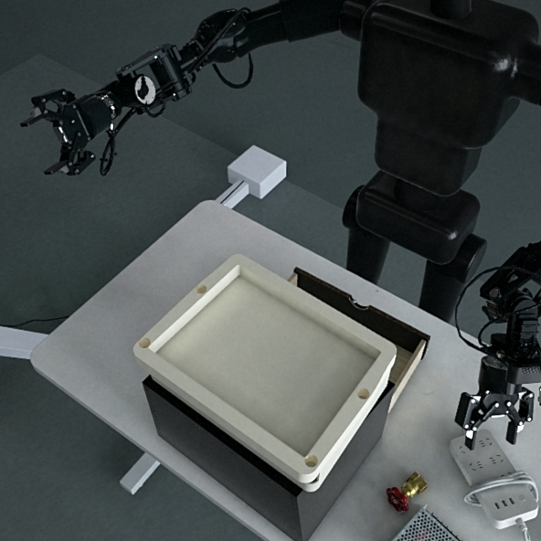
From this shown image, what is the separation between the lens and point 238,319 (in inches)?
45.53

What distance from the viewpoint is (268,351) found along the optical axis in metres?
1.115

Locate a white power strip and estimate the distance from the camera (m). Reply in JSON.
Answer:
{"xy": [485, 465], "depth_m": 1.224}

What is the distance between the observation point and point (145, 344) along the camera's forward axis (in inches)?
43.84

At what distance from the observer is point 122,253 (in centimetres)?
260.5

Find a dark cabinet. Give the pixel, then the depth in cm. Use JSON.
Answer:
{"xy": [197, 443], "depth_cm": 118.3}

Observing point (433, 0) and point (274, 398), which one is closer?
point (274, 398)

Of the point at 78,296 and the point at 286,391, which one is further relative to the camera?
the point at 78,296

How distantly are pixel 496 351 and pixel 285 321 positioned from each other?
36.8 centimetres

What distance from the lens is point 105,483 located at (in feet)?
6.651

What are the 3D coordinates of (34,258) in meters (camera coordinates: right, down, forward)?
(-0.904, -0.047, 2.594)

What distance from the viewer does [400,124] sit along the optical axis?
4.500 ft

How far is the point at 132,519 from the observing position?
1959 mm

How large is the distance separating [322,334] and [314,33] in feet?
2.105

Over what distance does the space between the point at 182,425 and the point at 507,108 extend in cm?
84.7

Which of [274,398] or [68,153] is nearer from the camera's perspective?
[274,398]

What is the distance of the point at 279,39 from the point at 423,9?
0.309 m

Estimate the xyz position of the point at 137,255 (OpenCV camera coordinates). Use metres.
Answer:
(-0.512, -0.058, 2.599)

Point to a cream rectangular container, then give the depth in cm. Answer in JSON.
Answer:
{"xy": [236, 324], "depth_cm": 114.9}

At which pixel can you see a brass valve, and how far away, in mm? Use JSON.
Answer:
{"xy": [419, 484], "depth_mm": 1222}

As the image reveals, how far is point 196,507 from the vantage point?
1.978 m
